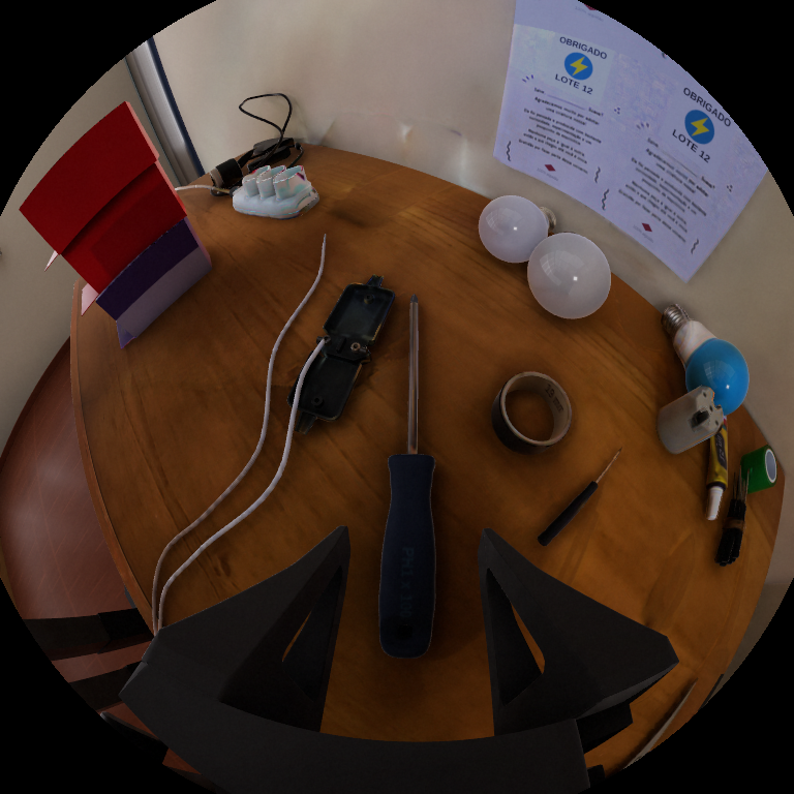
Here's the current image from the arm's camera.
What's the straight-line gap from fingertip to the small white light bulb at (x=510, y=222)? No need to be exact. Answer in a sentence.
Distance from the claw tips to the small white light bulb at (x=510, y=222) is estimated at 20 cm.
Say whether I should move up or down, in my camera's view, to point at the red purple box at (x=184, y=253). Answer in a sentence.
As shown by the wrist cam, the gripper reaches the red purple box at (x=184, y=253) in aim by moving up.
Determine the axial distance between the fingertips and the red purple box at (x=184, y=253). No need to be exact. Answer in a sentence.
Counting only the direction the gripper points, the red purple box at (x=184, y=253) is ahead of the jaw tips by 13 cm.
What left/right and up/down correction puts the tape roll at (x=549, y=392) dead ahead of the jaws? No need to be exact. Answer in a sentence.
For a straight-on approach to the tape roll at (x=549, y=392), shift the end effector 8 cm to the right and 3 cm up.
